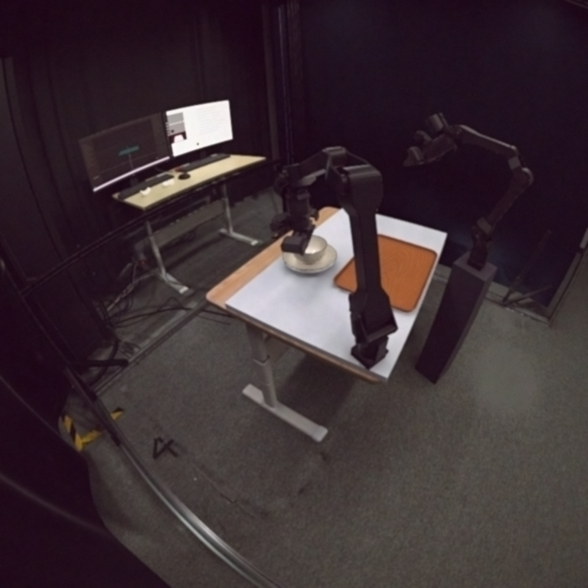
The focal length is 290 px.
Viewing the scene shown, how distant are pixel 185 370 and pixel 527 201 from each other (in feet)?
7.466

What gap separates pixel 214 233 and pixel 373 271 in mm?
2319

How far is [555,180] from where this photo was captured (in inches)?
44.89

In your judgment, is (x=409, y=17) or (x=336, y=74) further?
(x=336, y=74)

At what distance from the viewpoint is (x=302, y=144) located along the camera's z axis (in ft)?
6.325

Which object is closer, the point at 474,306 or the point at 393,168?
the point at 474,306

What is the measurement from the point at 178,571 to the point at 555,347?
2326mm

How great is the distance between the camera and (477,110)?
1215mm

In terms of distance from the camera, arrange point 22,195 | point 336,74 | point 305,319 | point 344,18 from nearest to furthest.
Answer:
point 305,319, point 22,195, point 344,18, point 336,74

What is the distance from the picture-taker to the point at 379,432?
1096 mm

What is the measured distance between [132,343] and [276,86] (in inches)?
84.95

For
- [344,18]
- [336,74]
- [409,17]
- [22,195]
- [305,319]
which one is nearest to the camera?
[305,319]

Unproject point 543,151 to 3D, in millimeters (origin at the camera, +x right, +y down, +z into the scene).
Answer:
(1471, -838, 1088)

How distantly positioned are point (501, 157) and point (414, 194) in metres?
0.697

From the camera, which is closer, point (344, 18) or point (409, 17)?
point (409, 17)

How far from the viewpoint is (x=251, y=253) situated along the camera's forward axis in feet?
7.407

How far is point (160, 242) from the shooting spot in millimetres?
1976

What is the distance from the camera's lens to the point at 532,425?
38.01 inches

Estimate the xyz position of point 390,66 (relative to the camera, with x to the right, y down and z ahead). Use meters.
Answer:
(0.615, -1.446, 1.346)

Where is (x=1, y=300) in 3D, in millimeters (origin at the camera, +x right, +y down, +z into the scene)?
(-1305, 29, 800)

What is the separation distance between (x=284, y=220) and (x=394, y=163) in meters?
1.472

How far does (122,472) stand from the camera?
938 mm

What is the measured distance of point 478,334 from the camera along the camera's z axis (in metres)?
1.467
